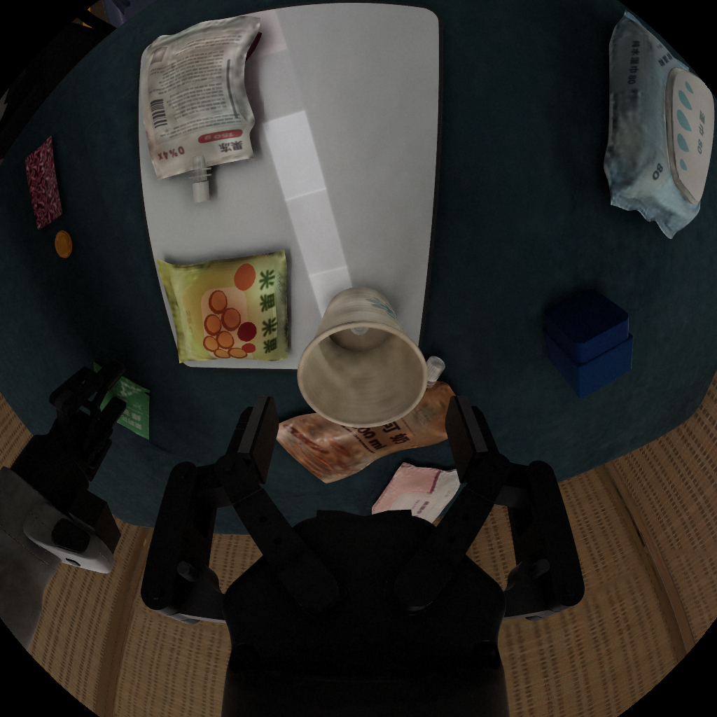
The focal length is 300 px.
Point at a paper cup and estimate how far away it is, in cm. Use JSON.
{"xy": [379, 375], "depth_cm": 21.9}
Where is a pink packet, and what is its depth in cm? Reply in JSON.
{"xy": [47, 209], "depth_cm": 16.4}
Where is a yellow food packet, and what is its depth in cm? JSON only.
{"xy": [210, 311], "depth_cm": 20.3}
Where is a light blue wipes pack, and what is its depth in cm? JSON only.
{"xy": [650, 178], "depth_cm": 12.1}
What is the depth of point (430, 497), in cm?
36.5
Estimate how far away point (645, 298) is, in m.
0.222
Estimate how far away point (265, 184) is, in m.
0.180
